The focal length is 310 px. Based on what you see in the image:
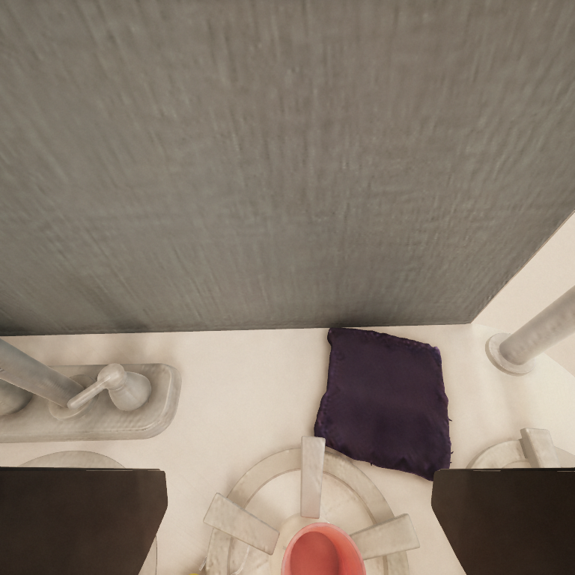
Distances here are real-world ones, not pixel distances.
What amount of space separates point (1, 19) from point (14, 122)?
4.3 cm

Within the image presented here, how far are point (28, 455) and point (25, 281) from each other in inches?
5.38

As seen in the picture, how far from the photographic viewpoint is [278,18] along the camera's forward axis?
11.8 centimetres

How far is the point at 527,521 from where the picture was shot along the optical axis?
53mm

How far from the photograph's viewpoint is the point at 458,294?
27.3 cm

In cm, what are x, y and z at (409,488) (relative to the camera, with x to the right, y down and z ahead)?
(9.1, 15.0, 23.2)

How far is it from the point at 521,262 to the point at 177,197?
253 mm

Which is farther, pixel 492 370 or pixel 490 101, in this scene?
pixel 492 370

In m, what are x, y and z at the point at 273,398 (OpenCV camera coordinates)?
(-0.012, 0.097, 0.270)

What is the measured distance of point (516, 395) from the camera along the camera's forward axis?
27.2 cm

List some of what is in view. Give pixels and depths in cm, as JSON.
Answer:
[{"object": "purple cloth", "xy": [394, 385], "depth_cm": 26.7}, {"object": "tap handle", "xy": [126, 394], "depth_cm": 23.3}]

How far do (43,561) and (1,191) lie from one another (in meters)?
0.21

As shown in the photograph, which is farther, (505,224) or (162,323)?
(162,323)

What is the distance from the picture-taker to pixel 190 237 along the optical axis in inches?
8.24

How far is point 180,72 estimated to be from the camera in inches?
5.17

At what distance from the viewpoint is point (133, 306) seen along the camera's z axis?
276 millimetres

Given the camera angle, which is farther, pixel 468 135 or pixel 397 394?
pixel 397 394

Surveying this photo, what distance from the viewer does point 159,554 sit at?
210mm
